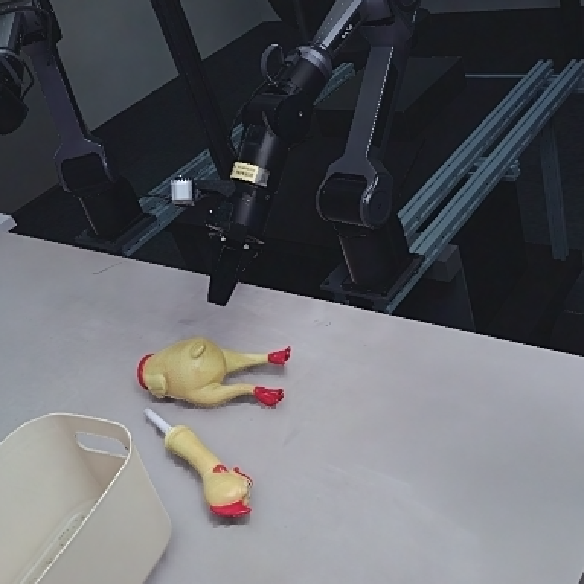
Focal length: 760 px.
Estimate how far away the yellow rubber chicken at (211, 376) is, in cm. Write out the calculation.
True span ~ 8.4 cm
Opposite edges: (209, 405), (215, 343)
Apparent span = sqrt((215 - 209)**2 + (405 - 343)**2) = 62 px
Depth = focal length * true span / apparent span = 760 * 8.4 / 62 = 103.0 cm
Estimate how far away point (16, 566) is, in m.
0.845
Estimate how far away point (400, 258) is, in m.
1.119
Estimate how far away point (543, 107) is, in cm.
146.1
